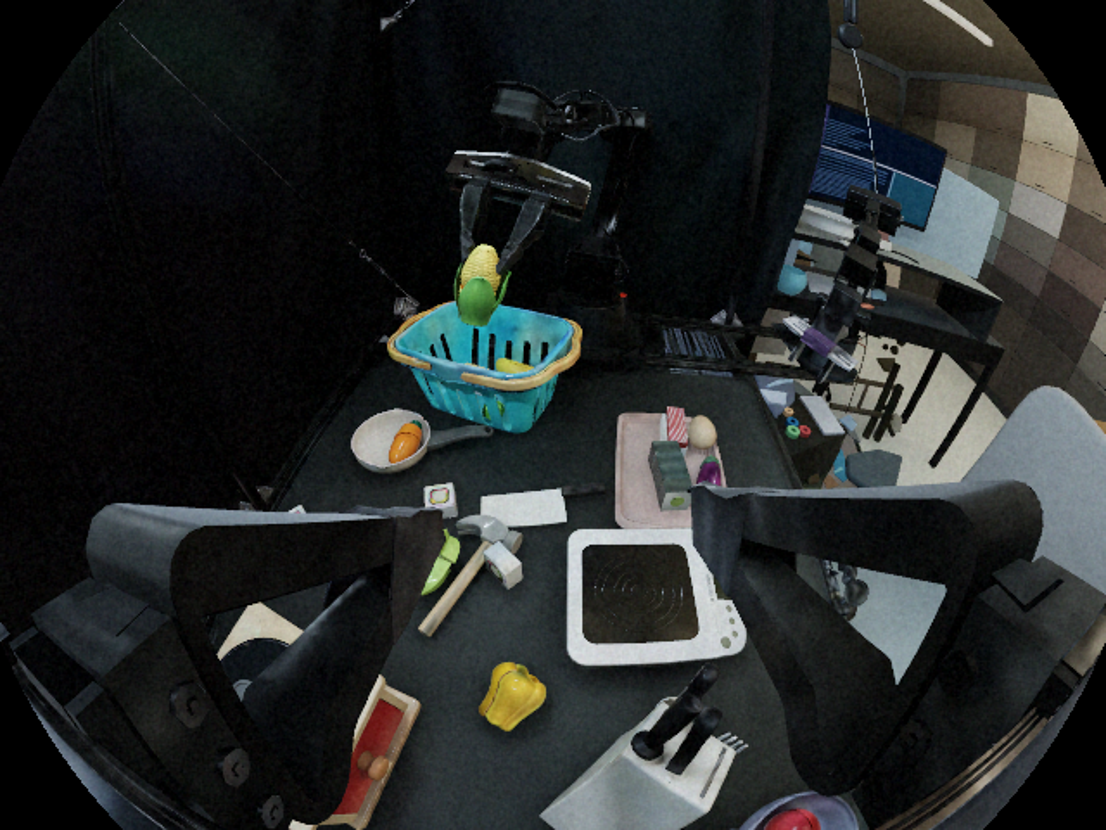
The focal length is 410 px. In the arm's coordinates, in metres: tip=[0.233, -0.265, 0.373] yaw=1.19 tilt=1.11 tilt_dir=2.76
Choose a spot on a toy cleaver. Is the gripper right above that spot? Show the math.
Toy cleaver: at (495, 505)
Where the gripper would land: (553, 712)
Gap right in the picture ≈ -0.072 m
Gap up in the picture ≈ 0.248 m
Picture right, in the arm's axes = (cos(yaw), sin(yaw)) = (cos(1.19), sin(1.19)) = (0.372, 0.928)
Picture up, in the arm's axes = (-sin(yaw), cos(yaw)) = (-0.928, 0.372)
Move = gap right · picture right + gap up · picture up = -0.072 · (0.372, 0.928) + 0.248 · (-0.928, 0.372) = (-0.257, 0.025) m
New position = tip + move = (0.233, -0.265) + (-0.257, 0.025) = (-0.024, -0.240) m
Distance to move = √((-0.257)² + 0.025²) = 0.258 m
Lined up (within 0.02 m)? 0.258 ≥ 0.02, so no
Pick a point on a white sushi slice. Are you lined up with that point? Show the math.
White sushi slice: at (503, 569)
Where the gripper would land: (553, 712)
Gap right in the picture ≈ -0.050 m
Gap up in the picture ≈ 0.139 m
Picture right, in the arm's axes = (cos(yaw), sin(yaw)) = (cos(1.19), sin(1.19)) = (0.372, 0.928)
Picture up, in the arm's axes = (-sin(yaw), cos(yaw)) = (-0.928, 0.372)
Move = gap right · picture right + gap up · picture up = -0.050 · (0.372, 0.928) + 0.139 · (-0.928, 0.372) = (-0.148, 0.005) m
New position = tip + move = (0.233, -0.265) + (-0.148, 0.005) = (0.085, -0.260) m
Distance to move = √((-0.148)² + 0.005²) = 0.148 m
Lined up (within 0.02 m)? 0.148 ≥ 0.02, so no
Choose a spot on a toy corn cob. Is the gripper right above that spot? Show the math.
Toy corn cob: at (474, 310)
Where the gripper would land: (553, 712)
Gap right in the picture ≈ -0.078 m
Gap up in the picture ≈ 0.297 m
Picture right, in the arm's axes = (cos(yaw), sin(yaw)) = (cos(1.19), sin(1.19)) = (0.372, 0.928)
Picture up, in the arm's axes = (-sin(yaw), cos(yaw)) = (-0.928, 0.372)
Move = gap right · picture right + gap up · picture up = -0.078 · (0.372, 0.928) + 0.297 · (-0.928, 0.372) = (-0.305, 0.038) m
New position = tip + move = (0.233, -0.265) + (-0.305, 0.038) = (-0.072, -0.227) m
Distance to move = √((-0.305)² + 0.038²) = 0.307 m
Lined up (within 0.02 m)? 0.307 ≥ 0.02, so no
